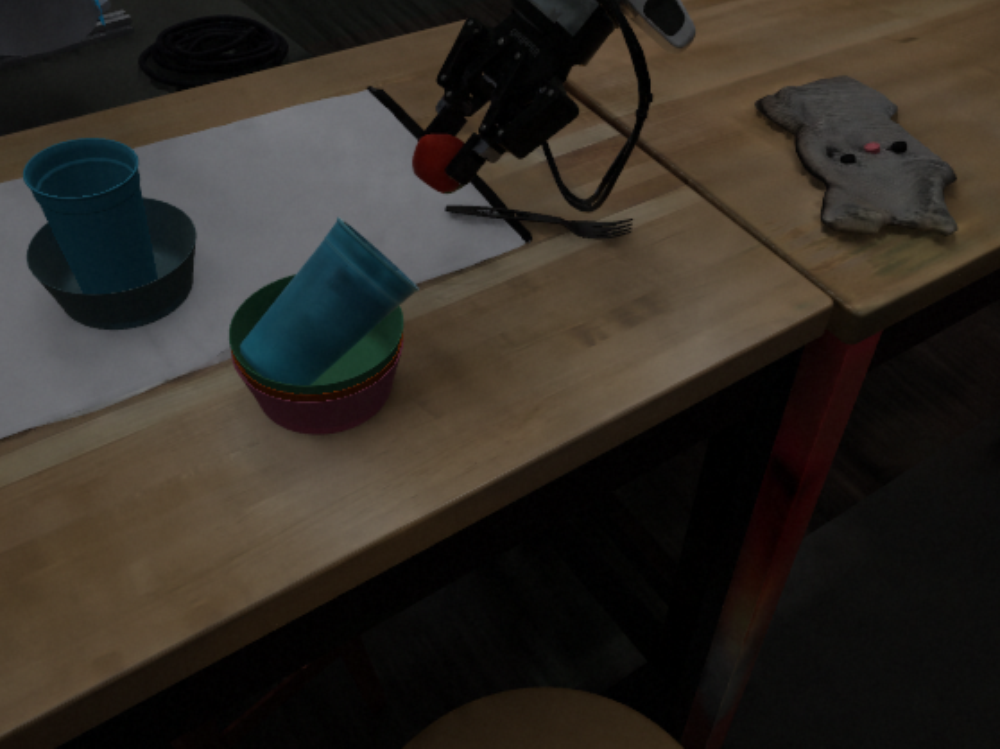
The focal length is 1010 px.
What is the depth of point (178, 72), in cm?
132.7
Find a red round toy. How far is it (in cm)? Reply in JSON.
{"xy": [432, 167], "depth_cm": 75.5}
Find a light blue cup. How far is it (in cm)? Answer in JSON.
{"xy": [291, 350], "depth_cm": 68.5}
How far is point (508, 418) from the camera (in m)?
0.758
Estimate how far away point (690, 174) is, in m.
1.012
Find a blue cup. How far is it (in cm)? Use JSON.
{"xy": [79, 185], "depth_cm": 76.7}
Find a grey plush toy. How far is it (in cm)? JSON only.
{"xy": [895, 183], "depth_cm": 100.8}
